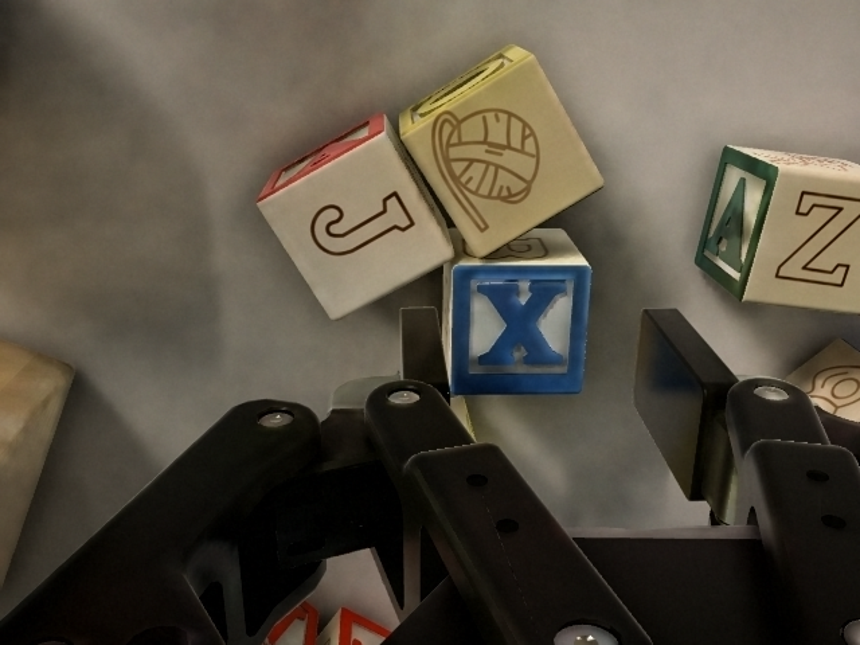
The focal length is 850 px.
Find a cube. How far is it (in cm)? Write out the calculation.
Position in the image: (348, 200)
Opposite edges: (290, 257), (423, 182)
Size in the image = √((423 − 290)² + (257 − 182)²) = 153 px
Actual size ≈ 3.2 cm
Distance = focal length × actual size ÷ size in the image = 850 × 3.2 ÷ 153 = 17.8 cm
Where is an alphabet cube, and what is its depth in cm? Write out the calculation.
Position in the image: (479, 139)
Opposite edges: (434, 189), (565, 110)
Size in the image = √((565 − 434)² + (189 − 110)²) = 153 px
Actual size ≈ 3.0 cm
Distance = focal length × actual size ÷ size in the image = 850 × 3.0 ÷ 153 = 16.7 cm
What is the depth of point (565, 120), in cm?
16.7
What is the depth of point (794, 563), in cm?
8.4
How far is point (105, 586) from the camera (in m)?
0.085
